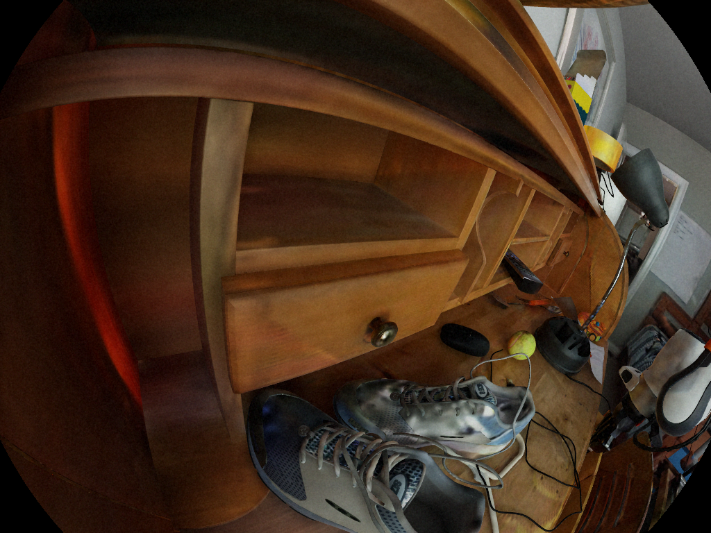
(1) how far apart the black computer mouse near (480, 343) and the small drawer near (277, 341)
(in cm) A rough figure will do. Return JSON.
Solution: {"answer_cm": 44}
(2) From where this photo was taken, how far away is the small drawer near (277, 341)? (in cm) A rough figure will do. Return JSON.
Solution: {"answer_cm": 14}
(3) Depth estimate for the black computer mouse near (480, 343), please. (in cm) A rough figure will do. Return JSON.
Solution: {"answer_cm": 47}
